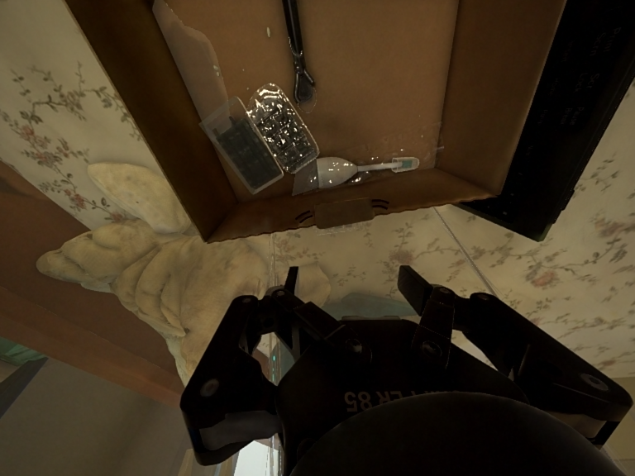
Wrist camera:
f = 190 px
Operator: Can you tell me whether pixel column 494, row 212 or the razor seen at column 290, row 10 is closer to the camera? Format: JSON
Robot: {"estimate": "razor seen at column 290, row 10"}
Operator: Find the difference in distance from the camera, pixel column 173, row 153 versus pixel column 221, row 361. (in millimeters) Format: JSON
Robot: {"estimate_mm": 100}
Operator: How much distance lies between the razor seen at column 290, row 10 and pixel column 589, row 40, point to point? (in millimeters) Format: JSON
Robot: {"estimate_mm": 213}
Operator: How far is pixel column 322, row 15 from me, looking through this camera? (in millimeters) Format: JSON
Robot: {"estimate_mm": 175}
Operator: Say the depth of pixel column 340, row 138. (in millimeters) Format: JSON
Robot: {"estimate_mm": 228}
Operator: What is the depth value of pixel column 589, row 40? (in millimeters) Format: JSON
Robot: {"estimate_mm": 123}
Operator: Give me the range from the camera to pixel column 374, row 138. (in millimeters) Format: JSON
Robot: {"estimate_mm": 229}
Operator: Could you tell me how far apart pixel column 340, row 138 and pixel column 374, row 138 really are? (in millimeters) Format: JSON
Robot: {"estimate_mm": 40}
